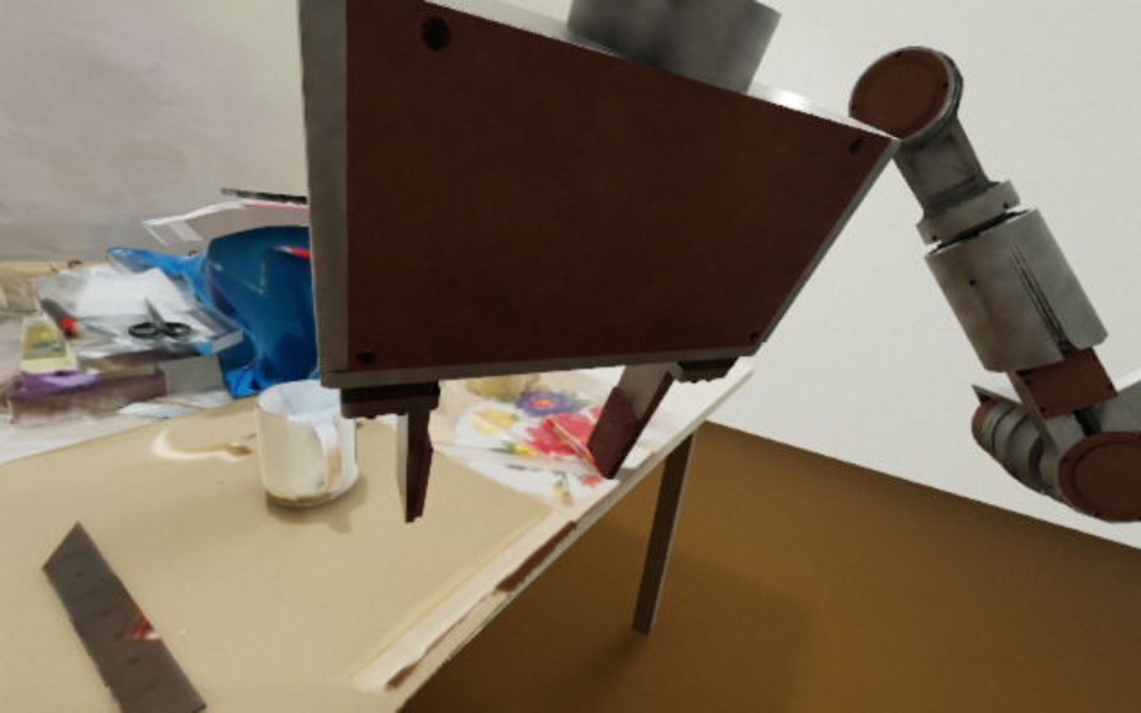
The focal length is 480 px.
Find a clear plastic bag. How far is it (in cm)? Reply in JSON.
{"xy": [104, 321], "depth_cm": 59.2}
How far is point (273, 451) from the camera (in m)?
0.415
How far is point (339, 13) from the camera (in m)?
0.070
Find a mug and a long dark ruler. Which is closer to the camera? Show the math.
Mug: pixel (303, 410), depth ≈ 47.9 cm
Long dark ruler: pixel (139, 687), depth ≈ 27.3 cm
Compare the depths: 27.3 < 47.9
Closer to the camera: long dark ruler
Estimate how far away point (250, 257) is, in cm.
60.2
